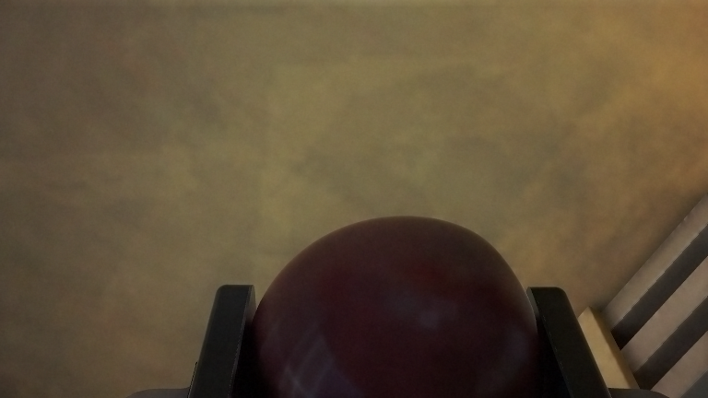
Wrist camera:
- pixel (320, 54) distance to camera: 8.5 inches.
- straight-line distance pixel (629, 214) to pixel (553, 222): 0.9 inches.
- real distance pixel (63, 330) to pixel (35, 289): 0.6 inches.
